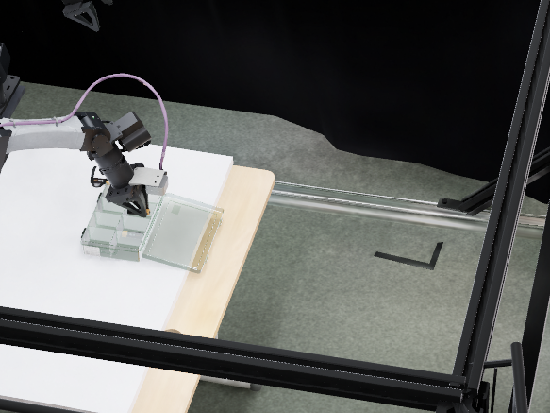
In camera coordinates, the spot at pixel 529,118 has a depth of 3.27 m.
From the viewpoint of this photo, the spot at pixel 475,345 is 2.93 m away.
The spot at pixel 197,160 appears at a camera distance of 4.66 m.
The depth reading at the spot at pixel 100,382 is 4.17 m.
